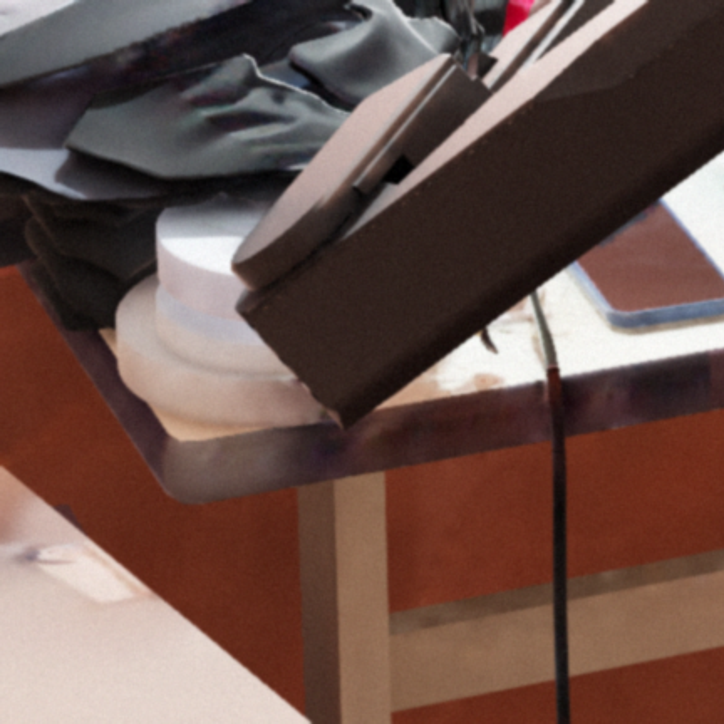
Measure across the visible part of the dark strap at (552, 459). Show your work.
True size ≈ 24.0 cm
Edge pixels: (542, 308), (569, 708)
Size in the image = √((569 − 542)² + (708 − 308)²) = 401 px
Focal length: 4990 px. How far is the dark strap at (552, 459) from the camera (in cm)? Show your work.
Depth = focal length × true size ÷ size in the image = 4990 × 24.0 ÷ 401 = 298.7 cm
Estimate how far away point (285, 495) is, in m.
3.477
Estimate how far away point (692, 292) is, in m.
2.932
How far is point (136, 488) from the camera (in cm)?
343.0
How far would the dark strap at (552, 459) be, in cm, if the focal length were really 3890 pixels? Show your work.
Depth = focal length × true size ÷ size in the image = 3890 × 24.0 ÷ 401 = 232.8 cm
